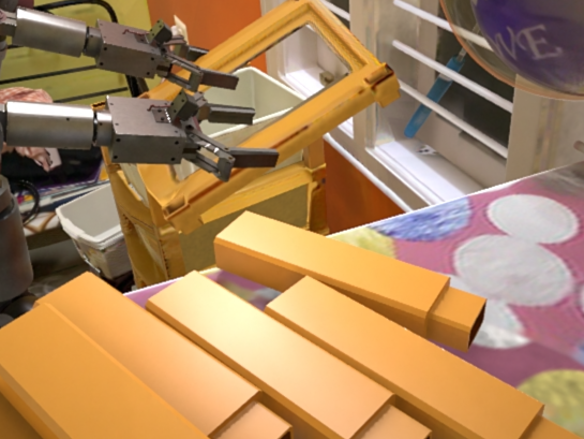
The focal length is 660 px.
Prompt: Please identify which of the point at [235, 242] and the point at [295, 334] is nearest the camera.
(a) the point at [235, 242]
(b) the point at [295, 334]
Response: b

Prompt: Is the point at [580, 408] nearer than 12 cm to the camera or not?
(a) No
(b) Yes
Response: a

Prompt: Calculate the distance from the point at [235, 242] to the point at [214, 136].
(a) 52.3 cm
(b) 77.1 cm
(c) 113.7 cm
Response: b

